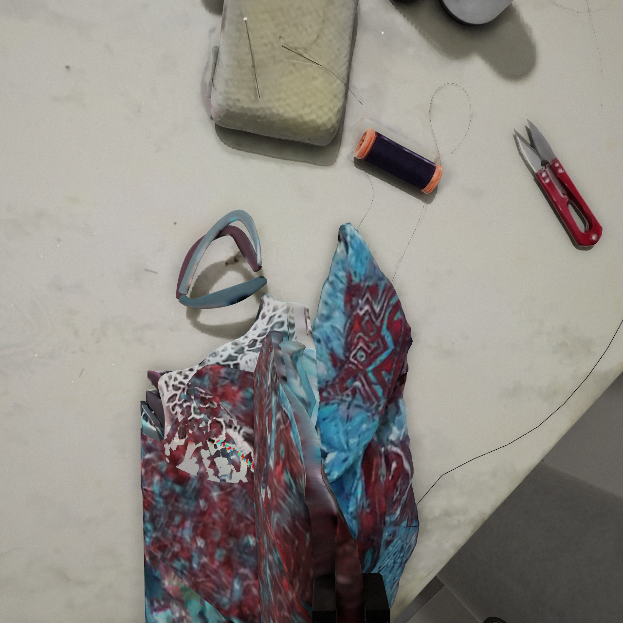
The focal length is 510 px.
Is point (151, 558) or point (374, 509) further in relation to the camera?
point (374, 509)

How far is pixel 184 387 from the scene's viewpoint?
277 mm

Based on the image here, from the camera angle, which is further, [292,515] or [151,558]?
[151,558]

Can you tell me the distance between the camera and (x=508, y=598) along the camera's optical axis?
0.40m

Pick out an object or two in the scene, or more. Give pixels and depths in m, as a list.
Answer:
- red thread snips [557, 186]: 0.376 m
- navy thread spool [389, 155]: 0.326 m

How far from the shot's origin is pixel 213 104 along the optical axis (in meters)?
0.29

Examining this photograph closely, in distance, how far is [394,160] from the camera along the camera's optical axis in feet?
1.07

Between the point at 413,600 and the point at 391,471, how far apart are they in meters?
0.71

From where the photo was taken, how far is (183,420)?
10.82 inches

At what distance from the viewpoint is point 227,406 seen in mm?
262

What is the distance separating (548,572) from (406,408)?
0.562 feet

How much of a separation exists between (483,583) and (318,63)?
426 millimetres

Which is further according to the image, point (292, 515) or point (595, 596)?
point (595, 596)

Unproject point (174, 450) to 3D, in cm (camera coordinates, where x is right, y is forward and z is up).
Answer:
(-7.5, 27.6, -7.6)

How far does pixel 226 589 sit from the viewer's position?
0.25 meters

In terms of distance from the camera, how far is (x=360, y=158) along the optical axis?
33.1 cm

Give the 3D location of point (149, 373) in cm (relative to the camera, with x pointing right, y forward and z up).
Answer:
(-9.6, 30.1, -3.7)

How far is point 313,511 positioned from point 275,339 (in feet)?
0.25
